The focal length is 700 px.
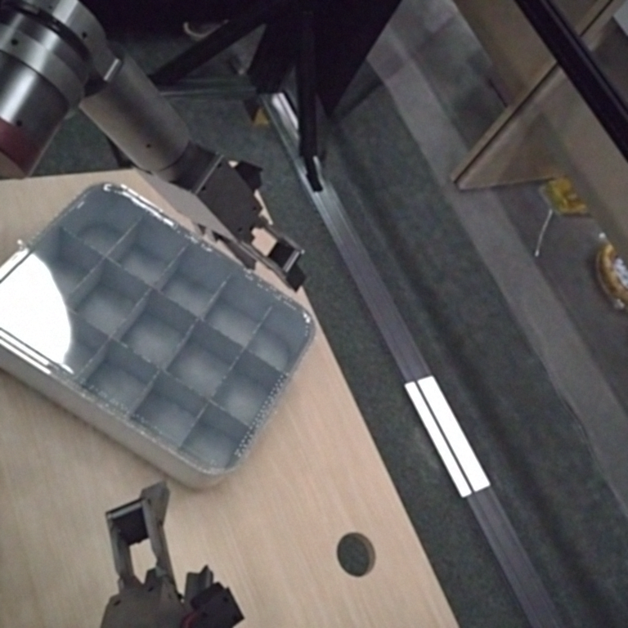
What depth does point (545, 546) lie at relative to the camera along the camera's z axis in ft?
5.320

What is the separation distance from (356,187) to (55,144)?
30.99 inches

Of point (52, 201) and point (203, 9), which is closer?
point (52, 201)

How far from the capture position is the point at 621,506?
176.8cm

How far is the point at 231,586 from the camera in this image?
71.8cm

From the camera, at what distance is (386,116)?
85.12 inches

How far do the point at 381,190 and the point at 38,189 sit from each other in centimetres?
126.7

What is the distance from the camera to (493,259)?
80.19 inches

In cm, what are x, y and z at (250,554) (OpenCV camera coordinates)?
(-6.7, 25.3, 74.1)

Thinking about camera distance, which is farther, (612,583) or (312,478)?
(612,583)

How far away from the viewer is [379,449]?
1.574 meters

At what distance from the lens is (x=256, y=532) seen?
0.755 metres

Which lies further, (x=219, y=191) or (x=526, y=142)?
(x=526, y=142)

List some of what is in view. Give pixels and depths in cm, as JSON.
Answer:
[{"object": "compartment box", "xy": [109, 428], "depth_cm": 71.0}, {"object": "clear plastic lid", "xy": [235, 348], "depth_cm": 75.8}]

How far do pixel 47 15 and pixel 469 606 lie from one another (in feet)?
4.602

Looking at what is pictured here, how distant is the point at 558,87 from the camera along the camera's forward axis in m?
1.807

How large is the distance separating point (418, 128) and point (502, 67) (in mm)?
329

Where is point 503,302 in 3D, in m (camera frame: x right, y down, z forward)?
(0.527, -0.033, 1.963)
